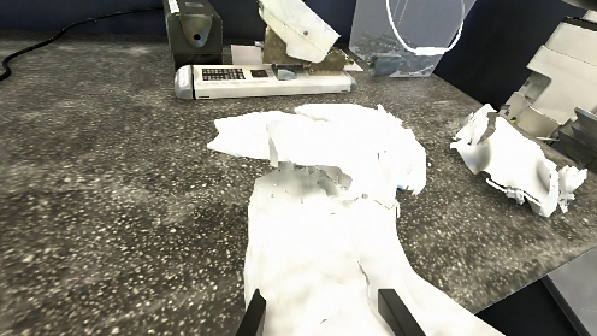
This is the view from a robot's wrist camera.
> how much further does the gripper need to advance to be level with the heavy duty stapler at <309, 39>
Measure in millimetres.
254 millimeters
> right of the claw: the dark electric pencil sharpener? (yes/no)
no
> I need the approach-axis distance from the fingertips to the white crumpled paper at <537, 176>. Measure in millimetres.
166 millimeters
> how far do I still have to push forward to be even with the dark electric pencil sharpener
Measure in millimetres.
244 millimeters
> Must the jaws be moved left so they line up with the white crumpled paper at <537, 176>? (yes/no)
no
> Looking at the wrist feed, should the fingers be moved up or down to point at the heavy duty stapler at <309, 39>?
up
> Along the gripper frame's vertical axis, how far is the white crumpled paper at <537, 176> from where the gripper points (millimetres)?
up: 50 millimeters
